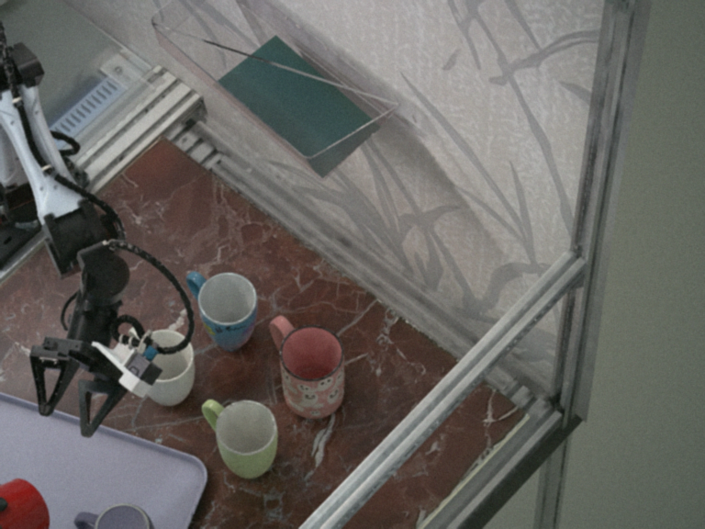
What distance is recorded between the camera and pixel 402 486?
11.419ft

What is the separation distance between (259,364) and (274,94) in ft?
1.361

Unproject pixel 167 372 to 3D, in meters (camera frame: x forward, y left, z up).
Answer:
(3.558, 0.260, -0.151)

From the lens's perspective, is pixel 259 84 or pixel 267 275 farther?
pixel 267 275

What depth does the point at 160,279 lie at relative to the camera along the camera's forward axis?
3.648 meters

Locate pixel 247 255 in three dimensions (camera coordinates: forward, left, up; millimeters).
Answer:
(3667, 152, 13)

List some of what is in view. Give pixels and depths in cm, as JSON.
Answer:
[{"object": "blue mug", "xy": [233, 312], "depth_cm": 360.1}, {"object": "clear bin", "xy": [238, 31], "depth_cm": 344.7}, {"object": "light green mug", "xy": [237, 446], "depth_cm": 350.1}, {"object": "pink patterned mug", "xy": [320, 380], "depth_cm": 343.4}]

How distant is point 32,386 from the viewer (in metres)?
3.564

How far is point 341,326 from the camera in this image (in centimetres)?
360.7

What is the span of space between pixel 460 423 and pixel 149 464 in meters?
0.435

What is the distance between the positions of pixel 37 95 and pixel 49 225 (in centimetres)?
17.0

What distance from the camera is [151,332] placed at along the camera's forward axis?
322.7cm

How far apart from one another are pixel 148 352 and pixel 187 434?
33.6 cm

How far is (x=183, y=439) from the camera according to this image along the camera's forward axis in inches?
138.59

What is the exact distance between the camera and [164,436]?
138.68 inches

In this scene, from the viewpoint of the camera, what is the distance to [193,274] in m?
3.549

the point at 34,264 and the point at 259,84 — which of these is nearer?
the point at 259,84
